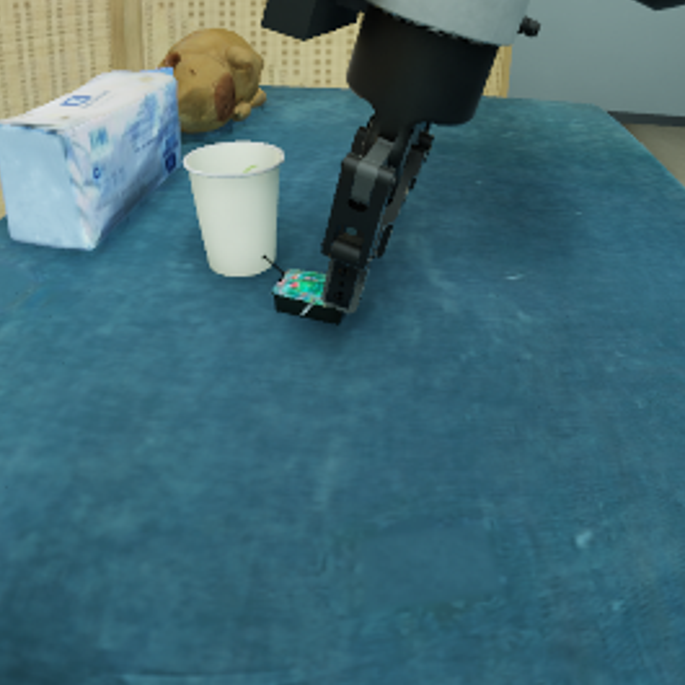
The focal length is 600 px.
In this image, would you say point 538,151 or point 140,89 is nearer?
point 140,89

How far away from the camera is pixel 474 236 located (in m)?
0.484

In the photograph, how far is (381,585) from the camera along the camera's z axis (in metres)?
0.235

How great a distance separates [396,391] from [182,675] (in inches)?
7.44

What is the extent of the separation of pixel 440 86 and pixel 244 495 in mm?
215

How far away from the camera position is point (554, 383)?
1.079ft

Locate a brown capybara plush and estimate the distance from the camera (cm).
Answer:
(213,91), 66.7 cm

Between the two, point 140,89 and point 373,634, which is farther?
point 140,89

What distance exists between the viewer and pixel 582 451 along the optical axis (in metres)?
0.285

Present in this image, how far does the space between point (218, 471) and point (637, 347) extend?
256 mm

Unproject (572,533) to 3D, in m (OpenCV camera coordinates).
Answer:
(0.094, 0.088, 0.246)

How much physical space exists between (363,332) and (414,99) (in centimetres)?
15.5

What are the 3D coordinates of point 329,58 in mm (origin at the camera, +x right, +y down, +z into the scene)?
(-40, -518, 1033)

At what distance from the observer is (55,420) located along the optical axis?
1.024 feet

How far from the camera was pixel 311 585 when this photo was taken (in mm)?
237

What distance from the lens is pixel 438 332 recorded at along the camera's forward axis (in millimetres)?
377

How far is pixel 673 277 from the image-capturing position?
413 millimetres

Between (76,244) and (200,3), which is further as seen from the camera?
(200,3)
